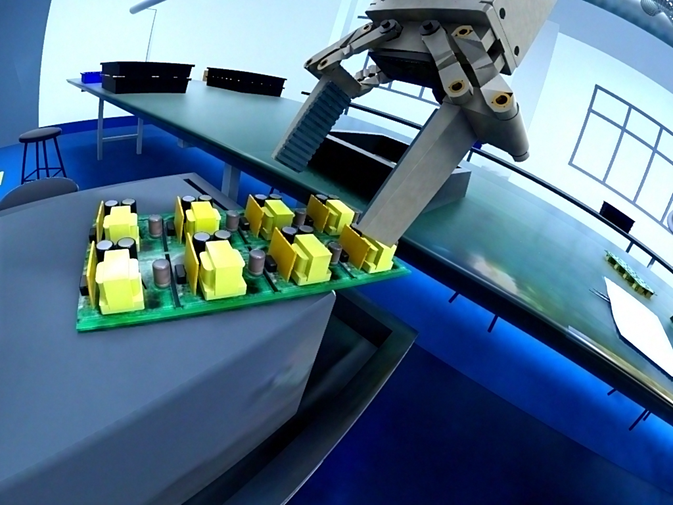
<question>From the camera's point of view, which is nearer: the circuit board seen at (332, 233) or the white paper sheet seen at (626, 310)?</question>
<answer>circuit board</answer>
<question>Estimate the depth separation of the spot at (647, 301) relative to the spot at (243, 395). [centimeters] Just the number.</question>
<answer>24.5</answer>
<question>If you measured from the camera, would the spot at (303, 141) or the spot at (149, 93) be closer?</question>
<answer>spot at (303, 141)</answer>
<question>Find the depth of the spot at (357, 262). [centimeters] Just the number.</question>
<answer>14.7</answer>
